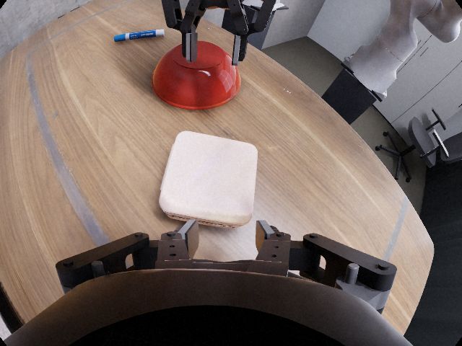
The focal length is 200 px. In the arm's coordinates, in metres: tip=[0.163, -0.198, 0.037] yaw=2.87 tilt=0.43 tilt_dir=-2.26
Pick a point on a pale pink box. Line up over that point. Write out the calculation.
Pale pink box: pixel (216, 198)
Where the gripper would land: (214, 239)
Gap right in the image ~ -0.004 m
Gap up in the image ~ 0.039 m
Image right, in the arm's axes = (cos(yaw), sin(yaw)) = (cos(2.87), sin(2.87)) = (-0.963, 0.268)
Image up, in the arm's axes = (-sin(yaw), cos(yaw)) = (-0.268, -0.963)
Move = gap right * image right + gap up * image up = -0.004 * (-0.963, 0.268) + 0.039 * (-0.268, -0.963) = (-0.007, -0.039) m
New position = tip + move = (0.163, -0.198) + (-0.007, -0.039) = (0.156, -0.237) m
Distance to move = sqrt((-0.007)**2 + (-0.039)**2) = 0.040 m
Lined up to begin with (within 0.02 m)? 0.040 >= 0.02, so no
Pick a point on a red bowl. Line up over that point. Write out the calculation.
Red bowl: pixel (193, 81)
Where the gripper would land: (214, 239)
Gap right in the image ~ -0.044 m
Gap up in the image ~ 0.213 m
Image right, in the arm's axes = (cos(yaw), sin(yaw)) = (cos(2.87), sin(2.87)) = (-0.963, 0.268)
Image up, in the arm's axes = (-sin(yaw), cos(yaw)) = (-0.268, -0.963)
Move = gap right * image right + gap up * image up = -0.044 * (-0.963, 0.268) + 0.213 * (-0.268, -0.963) = (-0.015, -0.217) m
New position = tip + move = (0.163, -0.198) + (-0.015, -0.217) = (0.148, -0.415) m
Distance to move = sqrt((-0.015)**2 + (-0.217)**2) = 0.218 m
Lined up to begin with (within 0.02 m)? 0.218 >= 0.02, so no
